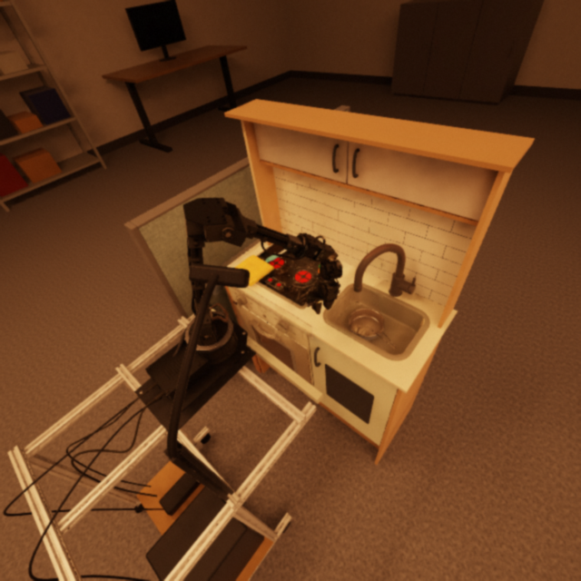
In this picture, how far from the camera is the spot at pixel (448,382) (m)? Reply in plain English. I'd estimate 1.32 meters.
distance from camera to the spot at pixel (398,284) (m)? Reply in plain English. 0.82 meters or so.
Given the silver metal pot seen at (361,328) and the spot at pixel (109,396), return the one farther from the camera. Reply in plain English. Probably the spot at pixel (109,396).
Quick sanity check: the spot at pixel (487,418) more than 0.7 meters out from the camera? Yep
